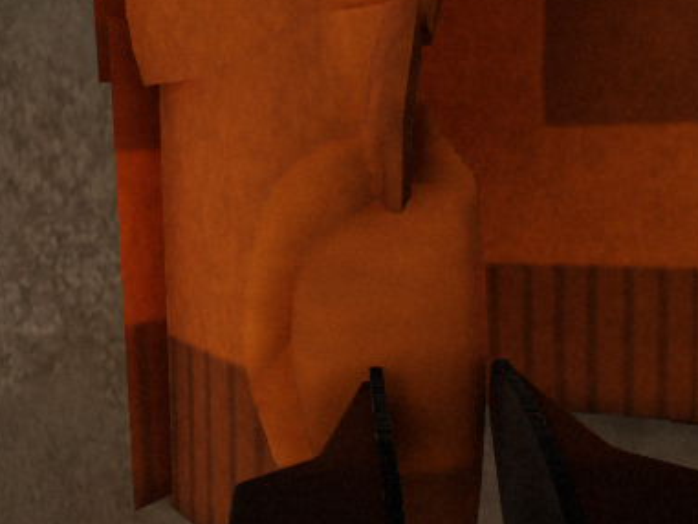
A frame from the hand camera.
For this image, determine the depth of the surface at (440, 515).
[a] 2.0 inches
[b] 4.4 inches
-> [b]
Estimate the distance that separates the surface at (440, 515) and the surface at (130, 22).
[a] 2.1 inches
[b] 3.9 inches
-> [b]
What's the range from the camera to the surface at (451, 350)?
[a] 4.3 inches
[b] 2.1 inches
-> [a]
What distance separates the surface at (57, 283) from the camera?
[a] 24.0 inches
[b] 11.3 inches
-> [b]
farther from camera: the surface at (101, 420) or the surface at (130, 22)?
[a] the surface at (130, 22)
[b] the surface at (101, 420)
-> [b]
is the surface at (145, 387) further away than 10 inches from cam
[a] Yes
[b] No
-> [b]
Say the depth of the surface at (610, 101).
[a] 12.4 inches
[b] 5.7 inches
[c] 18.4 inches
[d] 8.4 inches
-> [d]
